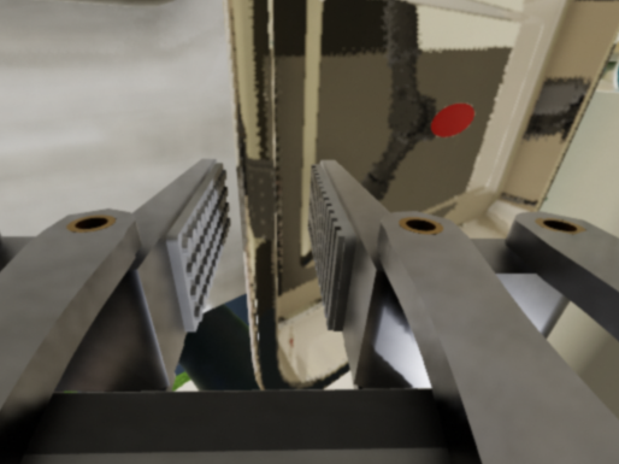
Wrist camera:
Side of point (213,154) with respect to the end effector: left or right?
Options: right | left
left
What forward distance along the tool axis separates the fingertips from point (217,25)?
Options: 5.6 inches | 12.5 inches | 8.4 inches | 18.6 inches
5.6 inches
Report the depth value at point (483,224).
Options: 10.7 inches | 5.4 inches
10.7 inches
